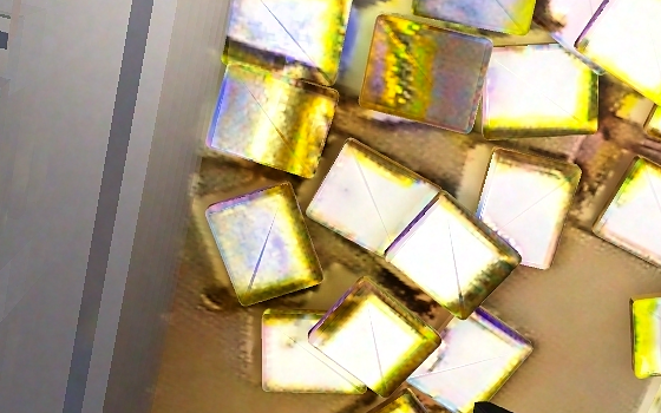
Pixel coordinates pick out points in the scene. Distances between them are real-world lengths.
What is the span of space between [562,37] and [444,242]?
65 millimetres

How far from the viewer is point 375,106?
26.3cm

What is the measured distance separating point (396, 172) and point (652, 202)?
7.5 centimetres

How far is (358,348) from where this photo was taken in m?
0.283

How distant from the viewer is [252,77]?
10.42 inches

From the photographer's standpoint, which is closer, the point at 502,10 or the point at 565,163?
the point at 502,10

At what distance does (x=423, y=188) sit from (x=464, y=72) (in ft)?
0.122

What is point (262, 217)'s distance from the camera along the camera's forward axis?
0.277 m

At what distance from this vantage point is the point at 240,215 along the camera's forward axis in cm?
27.7

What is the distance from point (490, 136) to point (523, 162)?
1.2 cm

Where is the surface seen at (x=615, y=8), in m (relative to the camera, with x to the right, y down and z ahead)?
(0.075, -0.052, 0.248)

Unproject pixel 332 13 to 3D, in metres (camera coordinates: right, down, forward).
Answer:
(0.000, -0.052, 0.259)

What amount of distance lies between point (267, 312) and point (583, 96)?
112 millimetres

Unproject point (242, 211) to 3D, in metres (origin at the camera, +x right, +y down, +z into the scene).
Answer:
(-0.025, 0.002, 0.276)

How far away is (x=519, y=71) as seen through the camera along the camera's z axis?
262 millimetres

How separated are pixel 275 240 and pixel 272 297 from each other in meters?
0.019

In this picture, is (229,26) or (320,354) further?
(320,354)

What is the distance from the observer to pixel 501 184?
272mm

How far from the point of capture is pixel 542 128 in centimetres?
26.7

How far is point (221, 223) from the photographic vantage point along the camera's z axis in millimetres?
278

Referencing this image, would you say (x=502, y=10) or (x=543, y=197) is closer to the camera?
(x=502, y=10)
